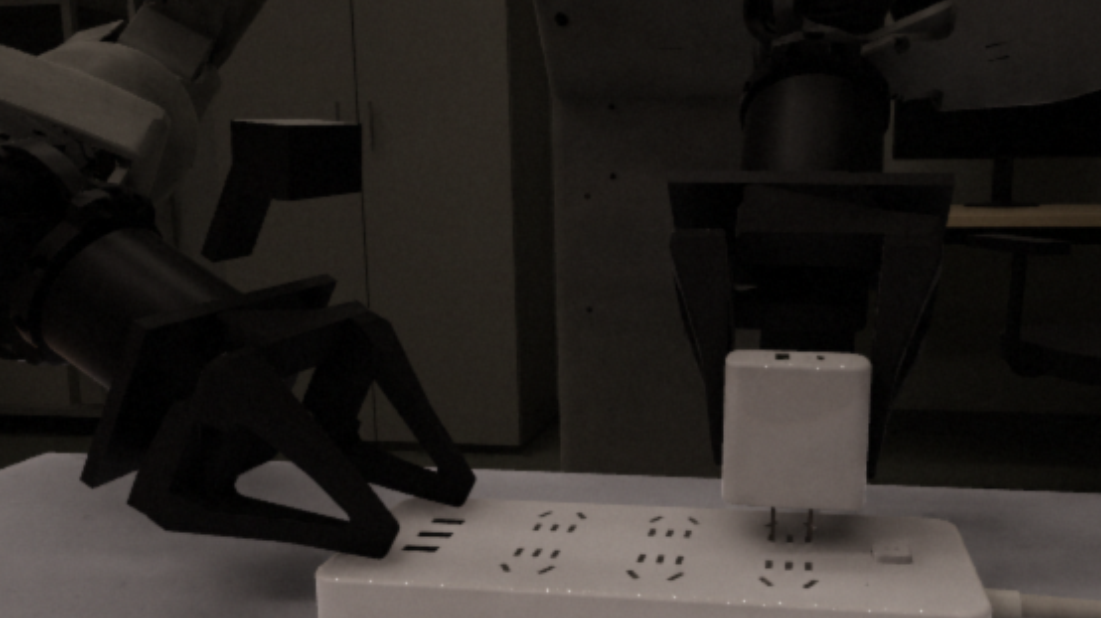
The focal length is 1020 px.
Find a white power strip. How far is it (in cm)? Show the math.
Location: (688, 573)
Edge pixels: (322, 565), (1021, 615)
Span in the image = √((1021 - 322)² + (615 - 565)²) = 701 px
Physical span ≈ 22.7 cm
Distance = focal length × physical span / span in the image = 1020 × 22.7 / 701 = 33.0 cm
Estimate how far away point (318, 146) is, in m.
0.34
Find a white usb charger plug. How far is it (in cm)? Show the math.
Location: (799, 400)
Edge pixels: (791, 508), (799, 352)
Span in the image = √((799 - 791)² + (508 - 352)²) = 156 px
Physical span ≈ 5.2 cm
Distance = focal length × physical span / span in the image = 1020 × 5.2 / 156 = 34.0 cm
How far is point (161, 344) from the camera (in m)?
0.33
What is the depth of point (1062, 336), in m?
2.15
